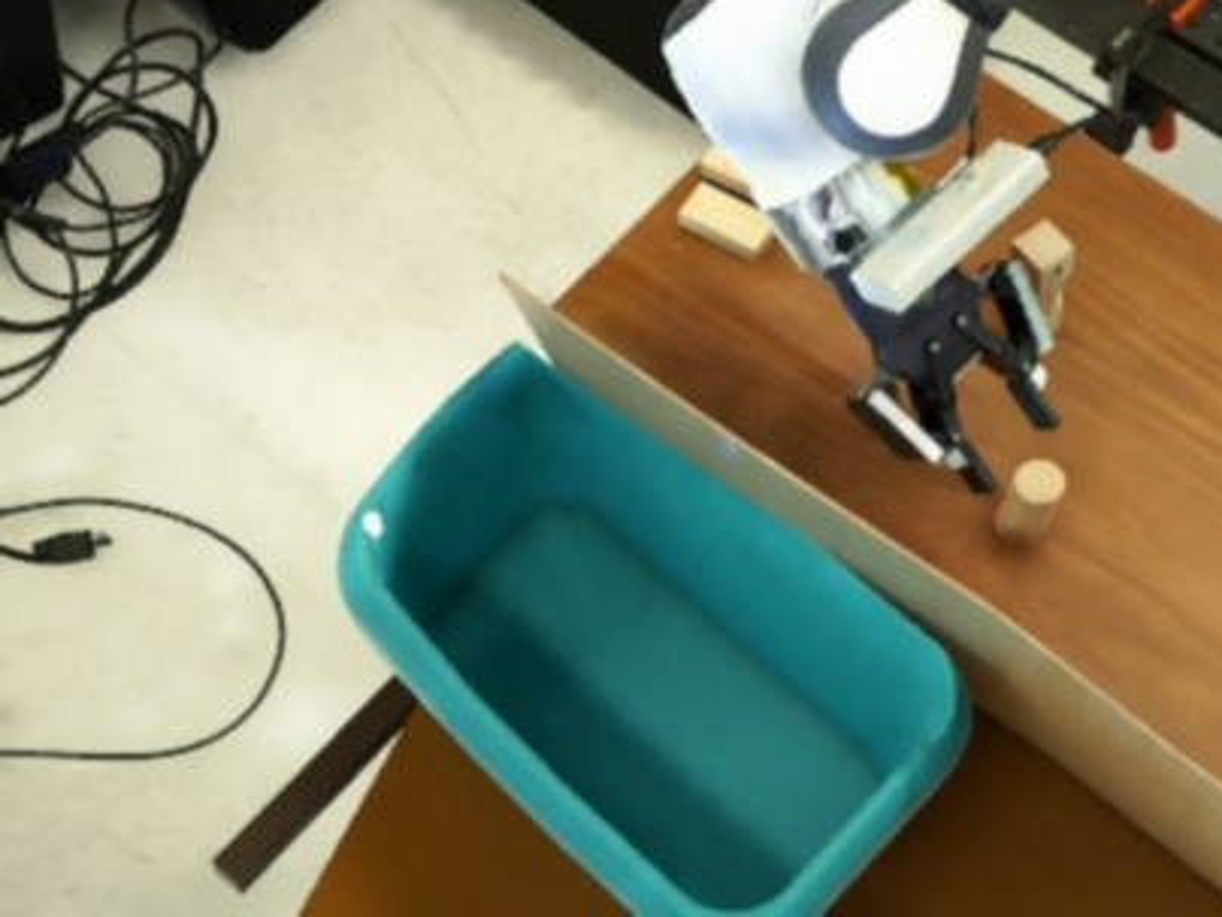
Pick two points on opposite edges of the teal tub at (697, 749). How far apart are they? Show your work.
True size ≈ 23.8 cm
Edge pixels: (511, 796), (764, 511)
Size in the image = √((764 − 511)² + (796 − 511)²) = 381 px
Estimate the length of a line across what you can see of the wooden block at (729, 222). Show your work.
True size ≈ 6.3 cm
Edge pixels: (686, 201), (771, 243)
Size in the image = √((771 − 686)² + (243 − 201)²) = 95 px
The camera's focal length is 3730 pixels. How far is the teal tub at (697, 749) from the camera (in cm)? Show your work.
Depth = focal length × true size / size in the image = 3730 × 23.8 / 381 = 233.0 cm
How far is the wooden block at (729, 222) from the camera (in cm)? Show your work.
Depth = focal length × true size / size in the image = 3730 × 6.3 / 95 = 247.4 cm
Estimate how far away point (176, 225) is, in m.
3.343
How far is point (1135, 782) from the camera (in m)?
2.244
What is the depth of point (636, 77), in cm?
344.4
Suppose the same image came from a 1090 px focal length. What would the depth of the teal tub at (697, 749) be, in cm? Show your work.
Depth = focal length × true size / size in the image = 1090 × 23.8 / 381 = 68.1 cm
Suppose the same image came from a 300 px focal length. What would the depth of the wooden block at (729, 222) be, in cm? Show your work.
Depth = focal length × true size / size in the image = 300 × 6.3 / 95 = 19.9 cm
